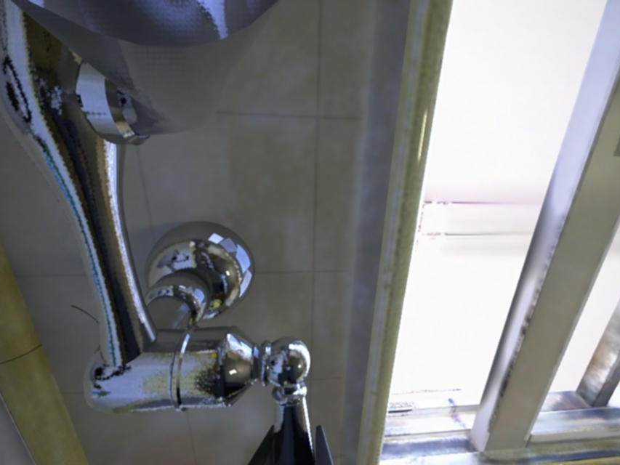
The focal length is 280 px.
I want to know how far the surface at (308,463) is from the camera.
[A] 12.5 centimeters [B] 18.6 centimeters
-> A
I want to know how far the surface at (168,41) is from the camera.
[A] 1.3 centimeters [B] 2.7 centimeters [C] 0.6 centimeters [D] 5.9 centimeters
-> D
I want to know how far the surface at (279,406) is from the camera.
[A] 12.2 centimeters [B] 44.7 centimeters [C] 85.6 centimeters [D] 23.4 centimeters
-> A
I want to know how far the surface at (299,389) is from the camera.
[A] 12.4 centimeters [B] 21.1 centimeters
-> A
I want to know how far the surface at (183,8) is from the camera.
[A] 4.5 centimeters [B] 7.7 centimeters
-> A
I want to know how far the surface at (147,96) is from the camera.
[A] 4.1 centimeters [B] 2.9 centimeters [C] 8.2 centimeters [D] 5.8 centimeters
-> B
